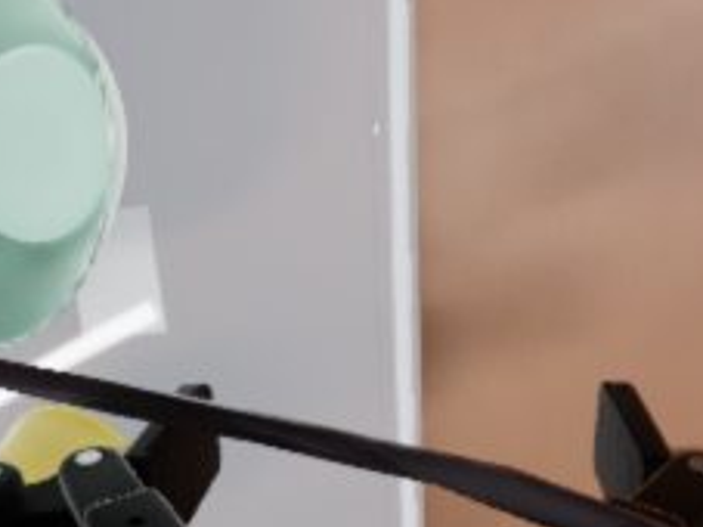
Query: Find the depth of pixel (23, 286).
Result: Roughly 222 millimetres from the viewpoint.
Query: In the actual world, pixel (466, 125) is how far from pixel (682, 404)?
Result: Approximately 129 millimetres.
Query: What's the depth to pixel (435, 327)?
Result: Maybe 232 millimetres.
Query: Give me the depth of pixel (478, 227).
Result: It's about 222 millimetres away.
Query: Distance between pixel (685, 113) and pixel (478, 227) please
Result: That's roughly 80 millimetres.
Query: What's the depth to pixel (682, 404)?
Result: I'd say 225 millimetres.
Query: Along the viewing direction, how far away is pixel (466, 125)?
Result: Around 215 millimetres.
Query: Pixel (23, 286) and pixel (500, 110): distance?
Result: Just about 172 millimetres.
